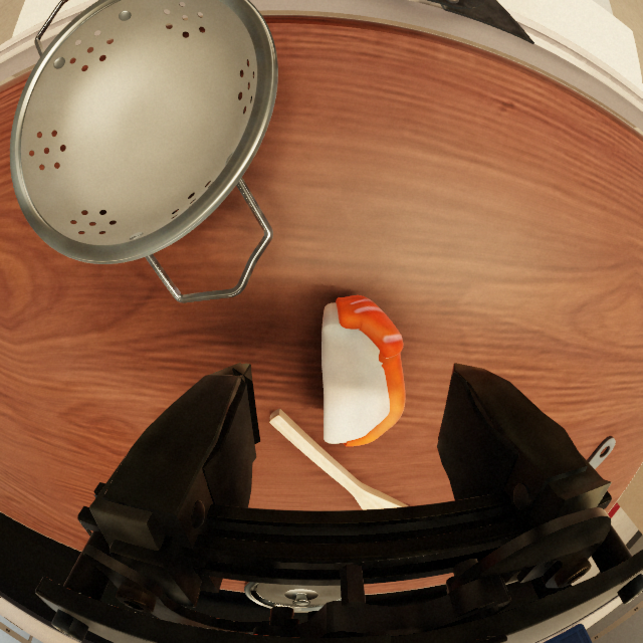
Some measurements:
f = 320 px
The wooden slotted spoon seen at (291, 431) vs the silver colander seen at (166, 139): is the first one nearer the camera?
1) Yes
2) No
2)
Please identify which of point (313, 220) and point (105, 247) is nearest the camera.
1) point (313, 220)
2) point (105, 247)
2)
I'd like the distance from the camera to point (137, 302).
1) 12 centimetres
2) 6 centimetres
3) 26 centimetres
1)
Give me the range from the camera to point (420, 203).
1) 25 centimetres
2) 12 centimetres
2)
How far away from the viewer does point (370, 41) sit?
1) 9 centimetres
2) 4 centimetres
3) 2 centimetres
1)
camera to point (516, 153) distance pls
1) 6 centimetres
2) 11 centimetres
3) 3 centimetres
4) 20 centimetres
2)
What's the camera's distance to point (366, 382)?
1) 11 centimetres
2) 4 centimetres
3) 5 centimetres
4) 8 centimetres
1)
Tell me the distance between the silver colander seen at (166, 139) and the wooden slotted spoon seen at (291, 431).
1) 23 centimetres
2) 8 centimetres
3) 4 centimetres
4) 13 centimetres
4)
